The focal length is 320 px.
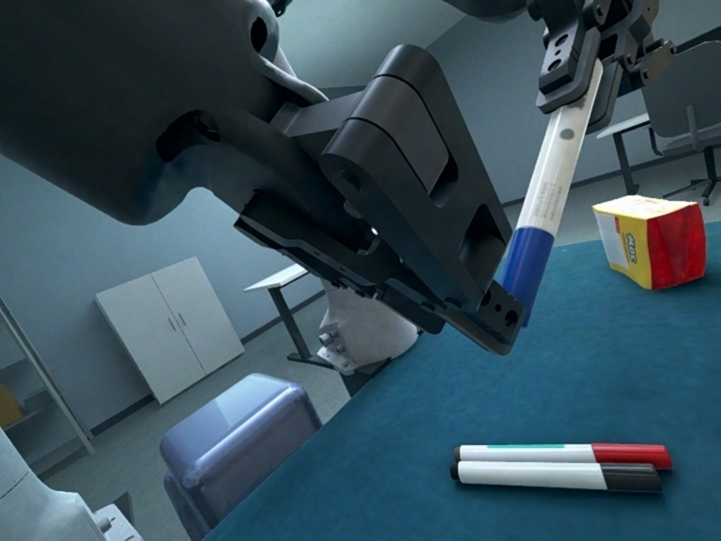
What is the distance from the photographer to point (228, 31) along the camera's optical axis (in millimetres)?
68

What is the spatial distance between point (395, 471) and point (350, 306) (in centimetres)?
26.0

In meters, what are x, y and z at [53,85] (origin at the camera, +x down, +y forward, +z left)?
(-0.034, 0.061, 0.057)

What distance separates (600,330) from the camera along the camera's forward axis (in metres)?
0.40

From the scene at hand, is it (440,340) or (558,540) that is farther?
(440,340)

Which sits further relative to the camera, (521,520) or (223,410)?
(223,410)

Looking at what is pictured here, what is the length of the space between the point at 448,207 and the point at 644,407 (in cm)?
33.8

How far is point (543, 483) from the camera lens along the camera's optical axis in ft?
0.80

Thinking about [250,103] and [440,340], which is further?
[440,340]

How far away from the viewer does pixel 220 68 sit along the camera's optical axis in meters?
0.07

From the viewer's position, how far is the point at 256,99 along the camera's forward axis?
70 millimetres

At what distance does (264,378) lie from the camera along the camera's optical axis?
1.977 ft

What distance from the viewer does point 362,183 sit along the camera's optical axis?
0.05 metres

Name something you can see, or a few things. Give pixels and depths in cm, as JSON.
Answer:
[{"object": "black-capped marker", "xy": [499, 471], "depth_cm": 25.9}, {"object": "white marker", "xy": [537, 452], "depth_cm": 26.0}, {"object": "blue-capped marker", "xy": [562, 141], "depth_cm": 15.0}, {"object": "yellow red snack box", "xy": [638, 250], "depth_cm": 43.4}]

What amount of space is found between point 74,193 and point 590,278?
63.2 cm

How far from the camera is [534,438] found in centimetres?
29.2

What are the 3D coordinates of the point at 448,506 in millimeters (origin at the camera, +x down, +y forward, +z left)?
(194, 265, -72)

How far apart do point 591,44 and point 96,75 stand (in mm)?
196
